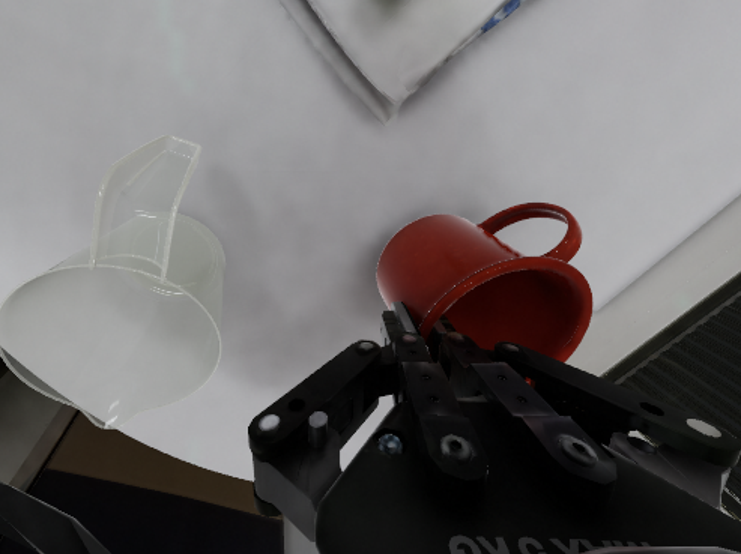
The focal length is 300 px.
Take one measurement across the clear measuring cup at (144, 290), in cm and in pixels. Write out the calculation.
Physical size ≈ 7.5 cm
Edge pixels: (88, 245), (220, 351)
Size in the image = √((220 − 88)² + (351 − 245)²) = 169 px
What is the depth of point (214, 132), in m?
0.17
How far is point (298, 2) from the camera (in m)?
0.15
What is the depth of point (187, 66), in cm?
15.3
